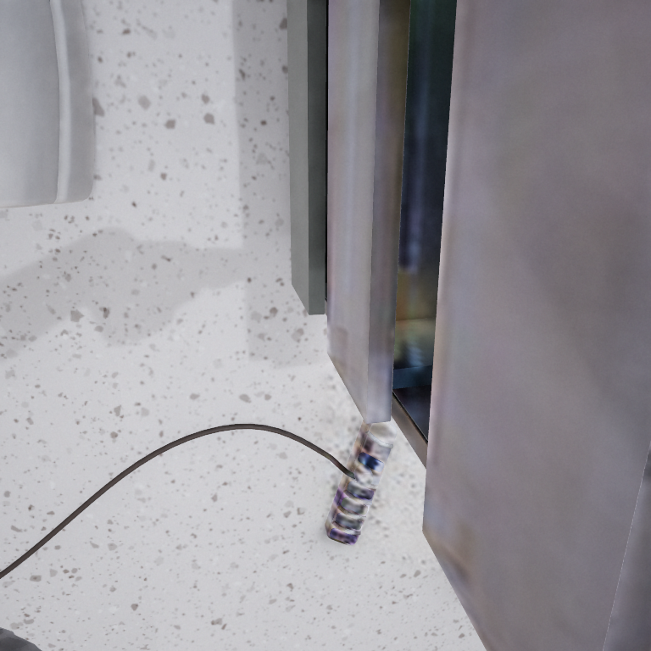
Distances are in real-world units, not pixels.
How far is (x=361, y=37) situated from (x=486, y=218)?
0.198m

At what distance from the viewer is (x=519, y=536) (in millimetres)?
199

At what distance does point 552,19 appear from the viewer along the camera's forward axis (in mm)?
162

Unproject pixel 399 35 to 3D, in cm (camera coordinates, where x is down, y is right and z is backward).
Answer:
(-16.5, 4.2, -31.3)

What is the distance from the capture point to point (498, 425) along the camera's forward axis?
209mm

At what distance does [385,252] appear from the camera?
0.353m

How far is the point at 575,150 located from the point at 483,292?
69 millimetres

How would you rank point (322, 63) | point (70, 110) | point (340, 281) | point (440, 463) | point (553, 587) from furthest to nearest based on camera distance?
1. point (70, 110)
2. point (322, 63)
3. point (340, 281)
4. point (440, 463)
5. point (553, 587)

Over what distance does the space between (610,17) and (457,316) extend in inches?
4.92

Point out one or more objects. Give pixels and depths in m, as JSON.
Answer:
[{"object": "power strip", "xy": [366, 475], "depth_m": 0.942}]

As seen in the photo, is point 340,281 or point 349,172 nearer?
point 349,172

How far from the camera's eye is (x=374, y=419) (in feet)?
1.283

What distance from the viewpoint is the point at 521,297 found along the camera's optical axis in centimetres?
18.7

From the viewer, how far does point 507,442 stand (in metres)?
0.203

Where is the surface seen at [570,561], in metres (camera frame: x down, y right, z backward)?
(0.073, 0.075, -0.169)

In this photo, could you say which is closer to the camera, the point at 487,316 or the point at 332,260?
the point at 487,316

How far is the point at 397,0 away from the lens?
30.7 cm

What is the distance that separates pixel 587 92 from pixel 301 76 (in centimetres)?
48.0
